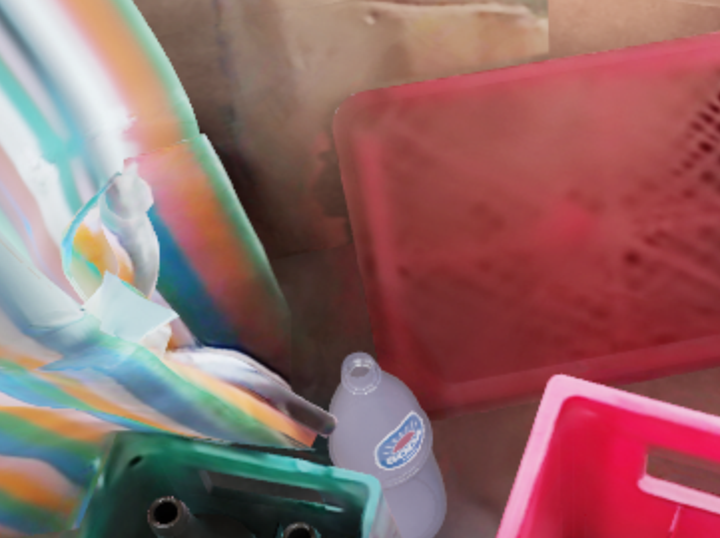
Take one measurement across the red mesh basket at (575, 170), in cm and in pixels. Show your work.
Physical span ~ 32.3 cm
Edge pixels: (586, 54), (642, 382)
Span in pixels = sqrt((642 - 586)**2 + (382 - 54)**2) = 333 px
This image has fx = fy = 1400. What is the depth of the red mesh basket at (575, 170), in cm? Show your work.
Depth = focal length * physical span / span in pixels = 1400 * 32.3 / 333 = 135.8 cm
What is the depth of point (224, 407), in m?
0.840
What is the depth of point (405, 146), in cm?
122.9
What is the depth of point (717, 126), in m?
1.253
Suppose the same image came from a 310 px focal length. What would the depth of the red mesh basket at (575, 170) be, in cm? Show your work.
Depth = focal length * physical span / span in pixels = 310 * 32.3 / 333 = 30.1 cm
